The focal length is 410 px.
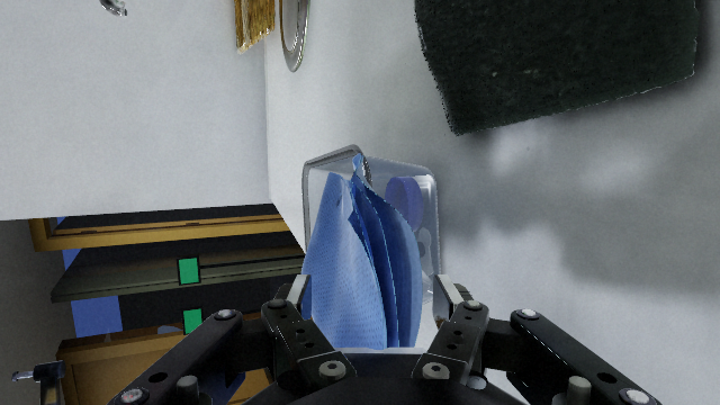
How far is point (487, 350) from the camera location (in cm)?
14.7

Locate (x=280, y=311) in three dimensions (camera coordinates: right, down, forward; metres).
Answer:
(-0.028, 0.039, 0.148)

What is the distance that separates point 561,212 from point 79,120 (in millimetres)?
924

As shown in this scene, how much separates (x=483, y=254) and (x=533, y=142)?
2.67 inches

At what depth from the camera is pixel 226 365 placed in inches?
5.63

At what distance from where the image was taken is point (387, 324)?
0.20m

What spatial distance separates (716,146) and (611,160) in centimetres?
3.2

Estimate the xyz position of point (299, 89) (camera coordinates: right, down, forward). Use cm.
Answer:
(-9.0, -16.9, 61.5)

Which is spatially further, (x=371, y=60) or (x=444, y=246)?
(x=371, y=60)

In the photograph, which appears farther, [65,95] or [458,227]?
[65,95]

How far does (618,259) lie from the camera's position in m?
0.15

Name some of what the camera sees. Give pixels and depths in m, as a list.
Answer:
- round metal disc [288,24]: 0.614 m

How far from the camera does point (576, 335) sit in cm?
16.6

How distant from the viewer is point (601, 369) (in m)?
0.11

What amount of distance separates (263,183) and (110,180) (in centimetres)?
31.4

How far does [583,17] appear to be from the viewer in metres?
0.14

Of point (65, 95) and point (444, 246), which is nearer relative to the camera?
point (444, 246)

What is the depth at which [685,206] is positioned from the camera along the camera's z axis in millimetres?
124
